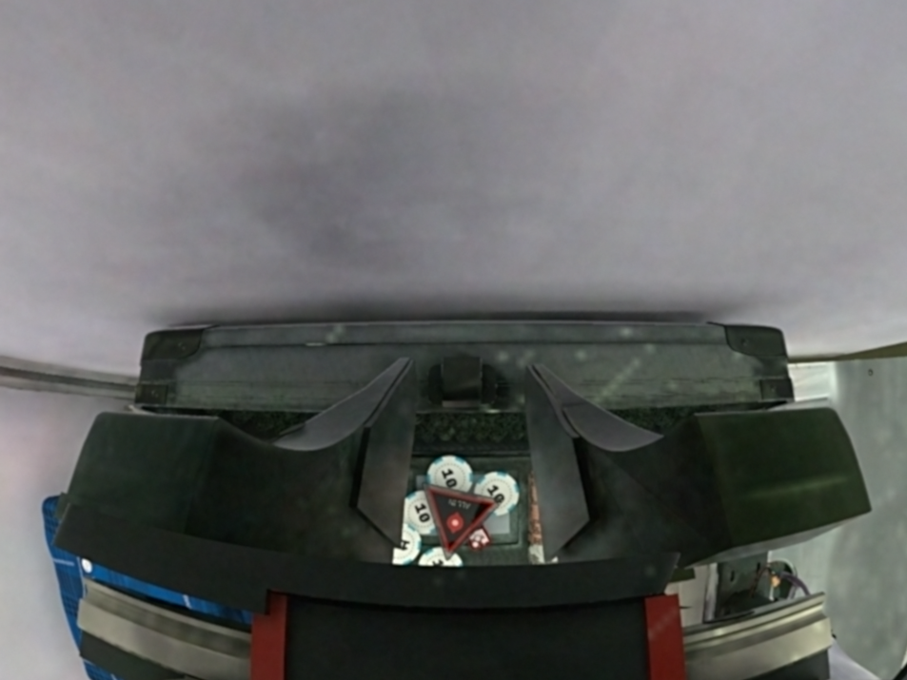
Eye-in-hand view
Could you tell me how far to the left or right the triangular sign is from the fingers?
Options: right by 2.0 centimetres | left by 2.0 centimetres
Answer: left by 2.0 centimetres
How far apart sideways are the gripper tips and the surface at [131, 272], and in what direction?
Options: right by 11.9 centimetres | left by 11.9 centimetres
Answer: left by 11.9 centimetres
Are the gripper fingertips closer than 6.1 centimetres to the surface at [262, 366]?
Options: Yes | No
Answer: No
